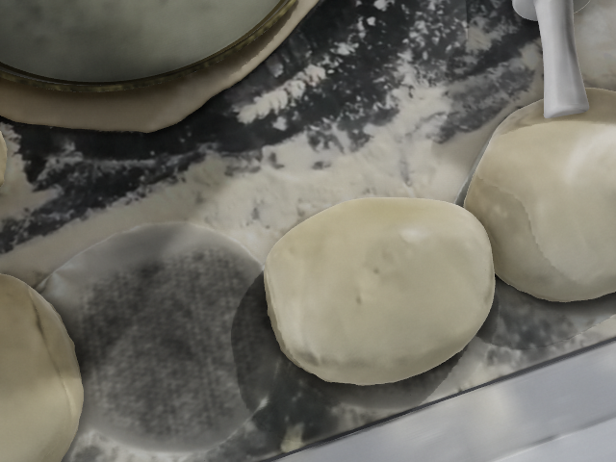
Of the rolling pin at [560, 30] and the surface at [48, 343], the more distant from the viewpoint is the rolling pin at [560, 30].
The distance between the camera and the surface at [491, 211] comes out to 20.8 inches.
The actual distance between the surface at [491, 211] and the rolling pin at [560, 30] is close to 6.7 inches.
